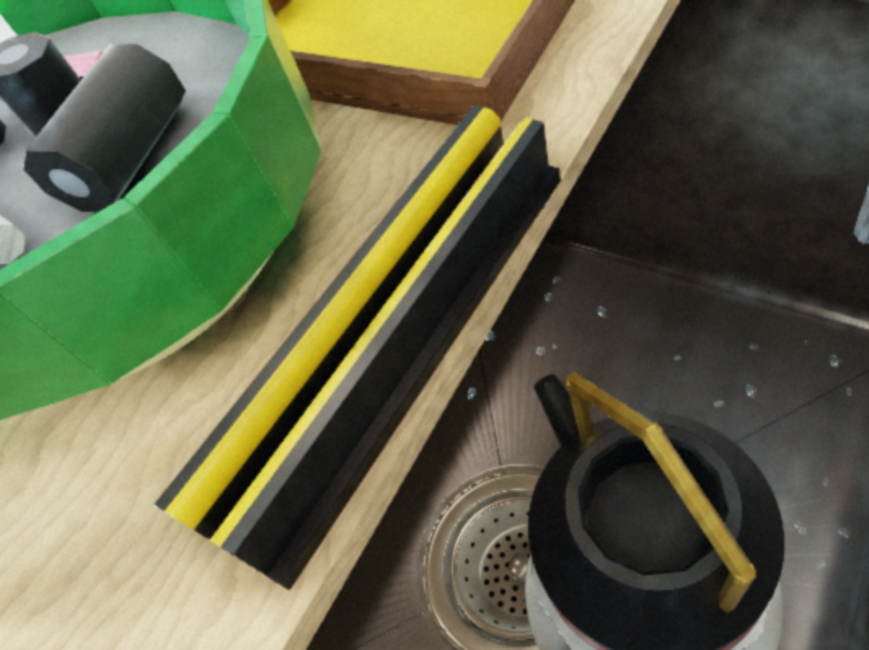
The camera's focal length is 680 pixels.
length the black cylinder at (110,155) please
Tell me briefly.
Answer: 0.049 metres.
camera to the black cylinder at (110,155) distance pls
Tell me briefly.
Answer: Depth: 0.176 metres.
